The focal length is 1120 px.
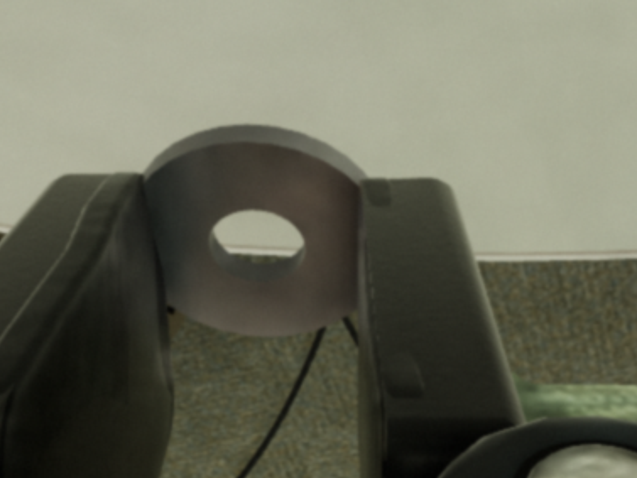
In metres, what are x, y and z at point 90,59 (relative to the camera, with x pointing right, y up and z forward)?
(-0.040, 0.031, 0.199)

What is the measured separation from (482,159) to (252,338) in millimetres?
927

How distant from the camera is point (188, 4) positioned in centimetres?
19.3

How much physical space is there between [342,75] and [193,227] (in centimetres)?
12.2

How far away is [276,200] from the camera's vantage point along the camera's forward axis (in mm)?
79

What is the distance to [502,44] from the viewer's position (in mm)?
195

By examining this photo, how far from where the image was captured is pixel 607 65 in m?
0.197

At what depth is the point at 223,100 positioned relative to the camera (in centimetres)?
20.2

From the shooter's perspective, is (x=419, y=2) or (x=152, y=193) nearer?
(x=152, y=193)

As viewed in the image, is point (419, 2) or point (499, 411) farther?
point (419, 2)

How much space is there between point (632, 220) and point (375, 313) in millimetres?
168

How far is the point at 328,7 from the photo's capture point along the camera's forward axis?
0.632 feet

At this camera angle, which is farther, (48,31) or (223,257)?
(48,31)

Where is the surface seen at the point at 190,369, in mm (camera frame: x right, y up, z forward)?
(-130, -132, 1144)

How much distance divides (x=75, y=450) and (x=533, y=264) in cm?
103.5

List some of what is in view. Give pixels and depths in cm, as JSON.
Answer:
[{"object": "washer", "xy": [200, 186], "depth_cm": 7.8}]

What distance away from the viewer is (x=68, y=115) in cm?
20.4

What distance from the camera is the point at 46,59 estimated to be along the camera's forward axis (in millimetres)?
199
